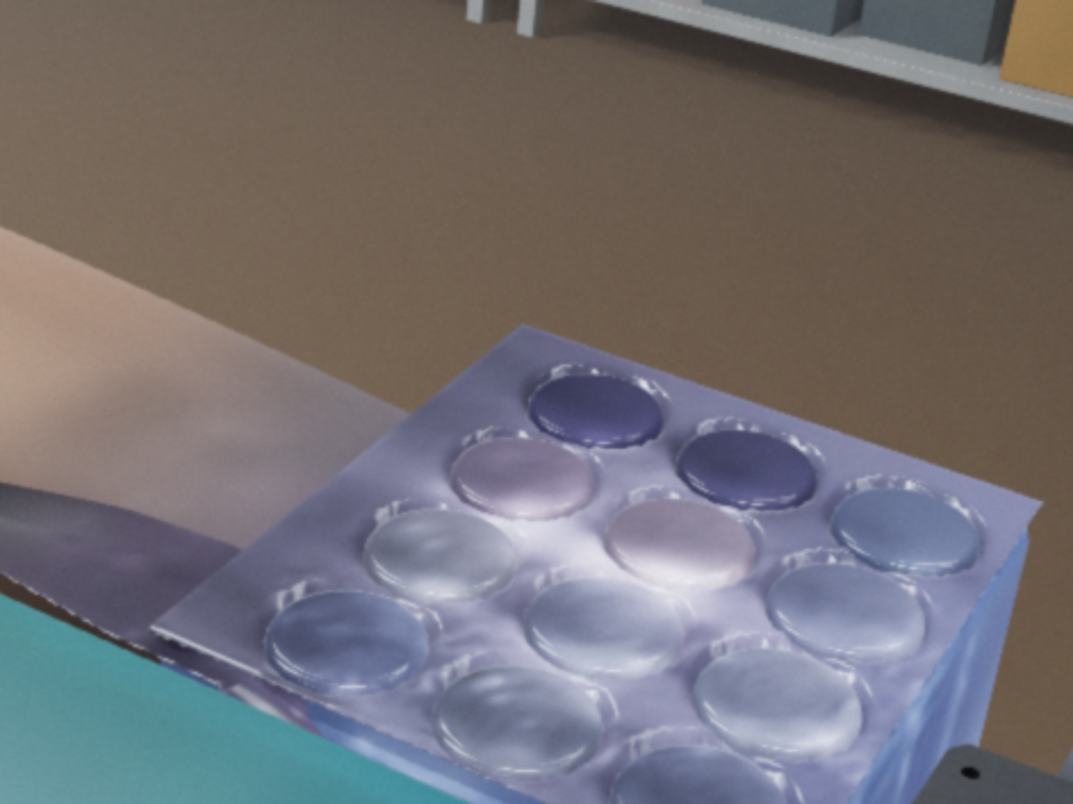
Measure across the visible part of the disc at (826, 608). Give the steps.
Actual span ≈ 6.0 cm
Edge pixels: (768, 599), (924, 625)
Span in pixels = √((924 - 768)² + (625 - 599)²) = 158 px
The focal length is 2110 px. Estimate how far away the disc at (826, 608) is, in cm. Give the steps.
Distance from the camera = focal length × actual span / span in pixels = 2110 × 6.0 / 158 = 80.1 cm
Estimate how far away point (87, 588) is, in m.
0.820
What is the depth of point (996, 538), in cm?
87.1
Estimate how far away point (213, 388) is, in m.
1.031
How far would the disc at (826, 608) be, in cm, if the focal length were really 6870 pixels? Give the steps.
Distance from the camera = focal length × actual span / span in pixels = 6870 × 6.0 / 158 = 260.9 cm
